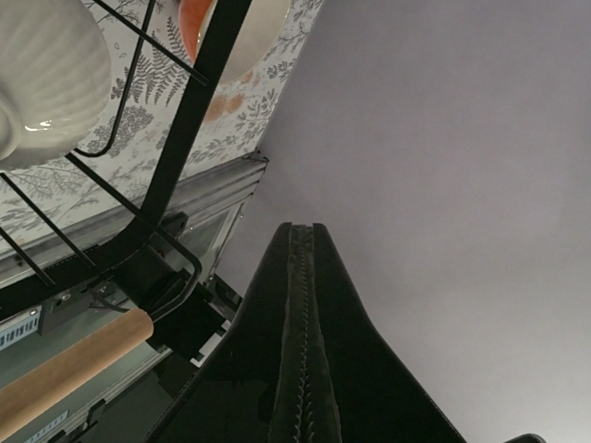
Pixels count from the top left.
(1) Which one's nearer, the spot at pixel (83,92) or the spot at pixel (376,188)? Reply in plain English.
Solution: The spot at pixel (83,92) is nearer the lens.
(2) Need depth of the spot at pixel (543,255) from the camera. I need it in inches. Reply in plain English.
Solution: It's 24.9 in away.
(3) Report the depth value at the spot at pixel (338,101). I need it in inches. Reply in plain English.
Solution: Roughly 27.6 in.
(4) Which is closest to the camera between the spot at pixel (191,237) and the spot at pixel (433,164)? Reply in plain English.
Solution: It's the spot at pixel (433,164).
(5) Let me know whether the spot at pixel (177,264) is farther from the camera than 20 in. Return a boolean.
Solution: true
(6) I need the actual distance from the spot at pixel (376,188) to the spot at pixel (191,237), not the on-screen one. I need it in inches. Reply in plain English.
Solution: 12.3 in or so.
(7) Please compute the straight-line distance between the spot at pixel (338,101) and the spot at pixel (433,164). I need it in inches. Reply in plain English.
Solution: Estimated: 6.7 in.
